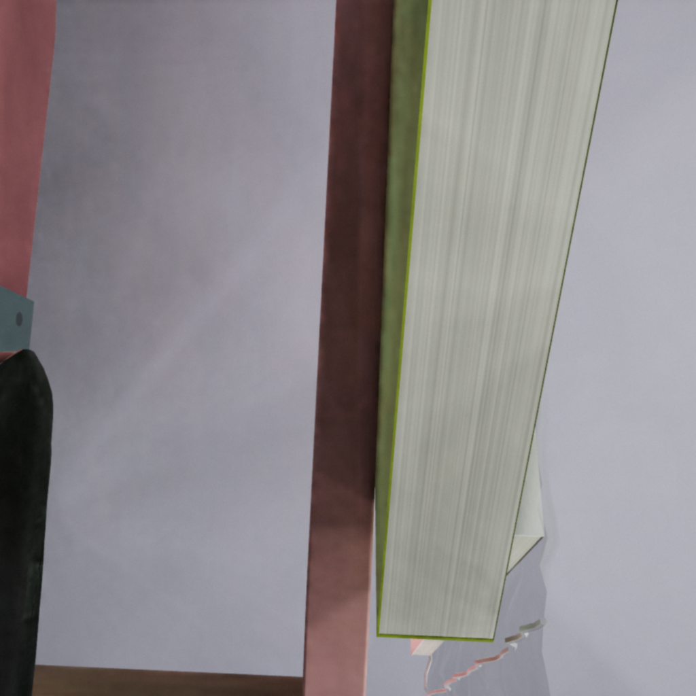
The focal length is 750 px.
How far off is the spot at pixel (338,223) from the pink tiered shelf at pixel (348,464), in metres? Round it. -> 0.06 m
In three-dimensional space, how far apart are the spot at pixel (436,282) and the spot at pixel (225,514), in metres? Round it. -> 0.55 m
Does the pink tiered shelf at pixel (348,464) lie beyond 0.088 m of the camera? Write 1 for yes and 0 for no. -> 1
Tell me how far into the scene the spot at pixel (436,282) sits, measured from the camera. Answer in metres. Round it. -> 0.11 m
What's the depth of the spot at pixel (331,431) in this frame, in metres? Round it. -> 0.18 m
which is deeper the spot at pixel (575,304) or the spot at pixel (344,110) -> The spot at pixel (575,304)
What depth does the camera see the spot at pixel (122,105) at, in metres? Round it. -> 0.51 m
How far does the spot at pixel (338,223) lie from the point of view of this shot, in metres? Round it. -> 0.18 m
